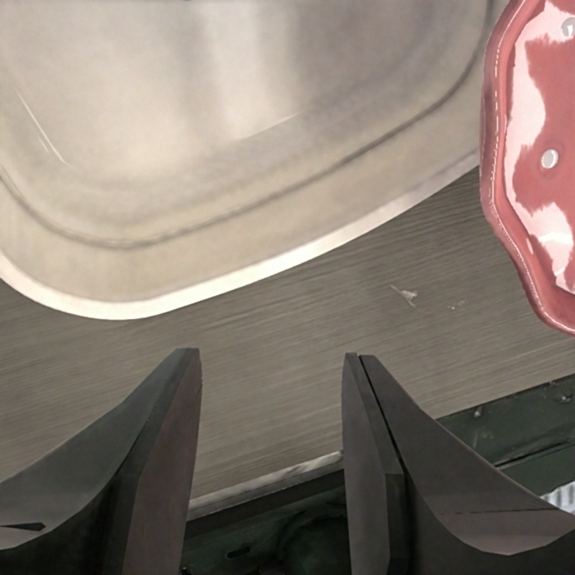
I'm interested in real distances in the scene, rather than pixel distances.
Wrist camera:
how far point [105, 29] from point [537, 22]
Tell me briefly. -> The distance is about 19.7 cm.
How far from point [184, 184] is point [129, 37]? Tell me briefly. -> Approximately 7.6 cm.
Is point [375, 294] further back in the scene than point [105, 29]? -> Yes.
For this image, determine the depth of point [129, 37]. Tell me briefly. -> Somewhere near 31.8 cm.
